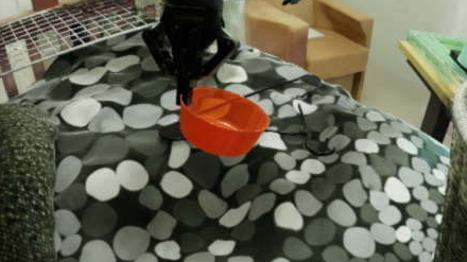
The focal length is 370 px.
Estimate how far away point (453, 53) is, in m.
0.810
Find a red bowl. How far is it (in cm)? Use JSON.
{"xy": [235, 120], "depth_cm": 52.4}
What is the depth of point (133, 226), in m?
0.501
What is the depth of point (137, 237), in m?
0.483
